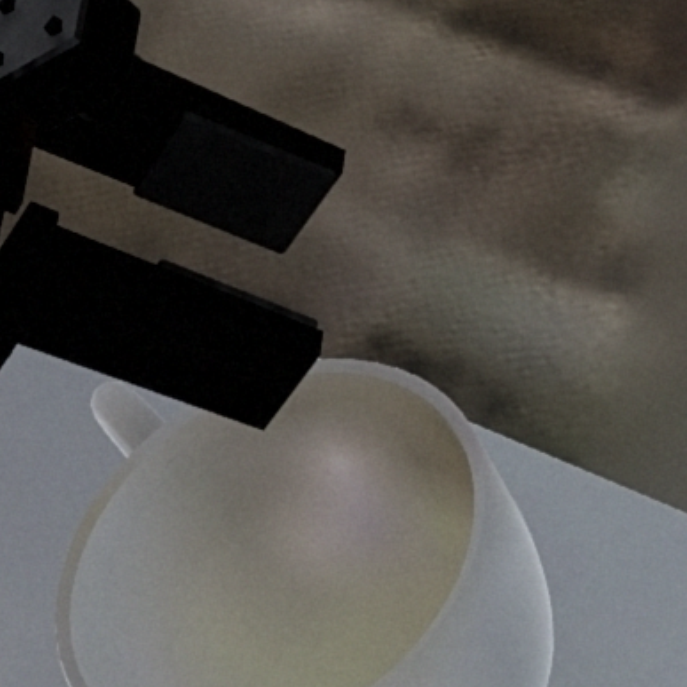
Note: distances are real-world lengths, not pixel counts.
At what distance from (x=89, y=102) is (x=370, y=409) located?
11.5 cm

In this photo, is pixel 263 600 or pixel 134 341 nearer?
pixel 134 341

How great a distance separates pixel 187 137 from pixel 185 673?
127 mm

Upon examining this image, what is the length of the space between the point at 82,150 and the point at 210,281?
0.184ft

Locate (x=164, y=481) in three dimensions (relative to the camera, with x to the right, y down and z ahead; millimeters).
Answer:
(-40, 31, 961)

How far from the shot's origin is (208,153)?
0.928 m

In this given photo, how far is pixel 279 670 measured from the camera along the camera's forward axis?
984mm

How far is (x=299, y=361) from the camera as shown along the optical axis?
0.899 metres

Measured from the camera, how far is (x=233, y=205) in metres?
0.939

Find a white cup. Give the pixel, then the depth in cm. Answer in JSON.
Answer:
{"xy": [386, 606], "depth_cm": 98.4}

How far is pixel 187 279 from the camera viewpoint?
89.2 centimetres

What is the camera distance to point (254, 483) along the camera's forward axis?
3.192 ft

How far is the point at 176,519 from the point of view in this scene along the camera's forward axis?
38.07 inches

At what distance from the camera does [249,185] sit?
0.934 metres

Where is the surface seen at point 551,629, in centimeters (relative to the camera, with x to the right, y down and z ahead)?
(4.5, 6.2, 93.7)

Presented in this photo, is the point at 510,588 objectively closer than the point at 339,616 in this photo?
Yes
